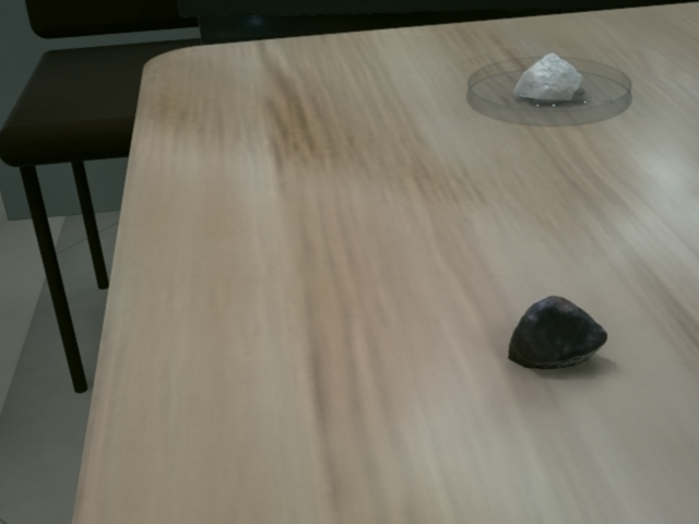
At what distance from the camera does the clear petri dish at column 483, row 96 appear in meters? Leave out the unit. 0.548
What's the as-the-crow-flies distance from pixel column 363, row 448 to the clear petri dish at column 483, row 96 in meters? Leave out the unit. 0.303
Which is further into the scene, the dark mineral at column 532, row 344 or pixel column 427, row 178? pixel column 427, row 178
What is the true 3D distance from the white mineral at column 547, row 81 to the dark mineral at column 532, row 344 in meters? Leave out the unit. 0.255
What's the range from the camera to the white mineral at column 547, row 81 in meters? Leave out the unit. 0.533
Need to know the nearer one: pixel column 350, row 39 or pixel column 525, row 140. pixel column 525, row 140
